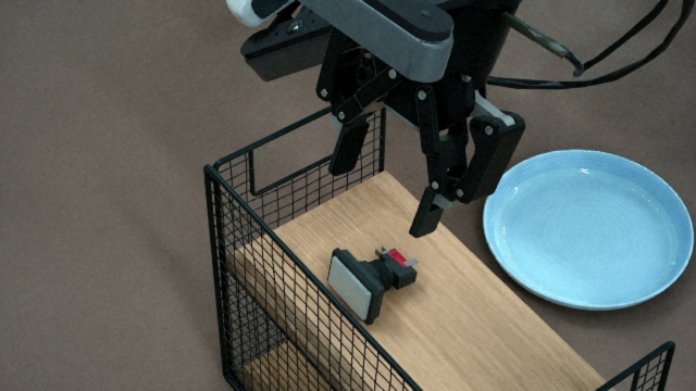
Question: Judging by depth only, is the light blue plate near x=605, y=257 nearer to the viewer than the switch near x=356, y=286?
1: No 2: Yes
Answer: 1

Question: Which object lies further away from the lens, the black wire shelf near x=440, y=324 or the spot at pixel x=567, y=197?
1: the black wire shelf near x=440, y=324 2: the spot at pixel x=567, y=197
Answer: 2

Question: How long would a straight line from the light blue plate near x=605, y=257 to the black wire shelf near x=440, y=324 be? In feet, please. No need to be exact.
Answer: 1 ft.

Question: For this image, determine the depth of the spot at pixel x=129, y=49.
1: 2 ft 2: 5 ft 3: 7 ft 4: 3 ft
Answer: 2

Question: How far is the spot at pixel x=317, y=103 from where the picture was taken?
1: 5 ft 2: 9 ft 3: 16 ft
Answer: 1

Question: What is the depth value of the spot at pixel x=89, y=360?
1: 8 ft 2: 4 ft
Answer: 2

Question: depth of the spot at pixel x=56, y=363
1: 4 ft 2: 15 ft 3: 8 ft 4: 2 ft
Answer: 1

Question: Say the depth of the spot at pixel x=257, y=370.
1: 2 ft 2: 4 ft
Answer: 2

